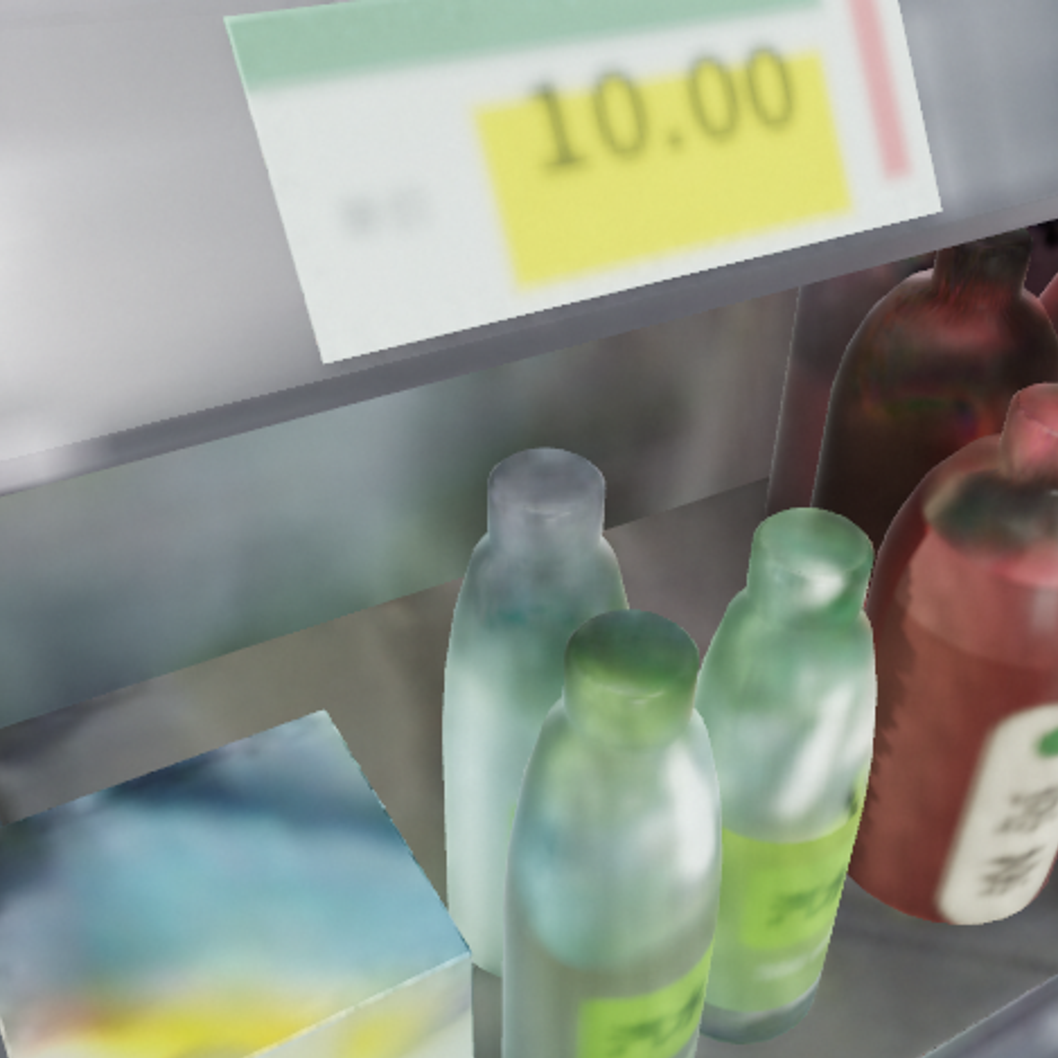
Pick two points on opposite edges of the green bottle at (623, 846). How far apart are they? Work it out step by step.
Physical span ≈ 5.5 cm
Opposite edges: (508, 845), (721, 847)
Apparent span = √((721 - 508)² + (847 - 845)²) = 213 px
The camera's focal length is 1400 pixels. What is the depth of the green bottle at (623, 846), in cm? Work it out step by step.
Depth = focal length · physical span / apparent span = 1400 · 5.5 / 213 = 36.2 cm
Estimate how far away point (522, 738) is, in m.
0.40
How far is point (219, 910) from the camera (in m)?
0.36
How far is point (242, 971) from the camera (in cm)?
35.1
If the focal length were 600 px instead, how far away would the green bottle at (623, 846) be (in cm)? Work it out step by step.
Depth = focal length · physical span / apparent span = 600 · 5.5 / 213 = 15.5 cm
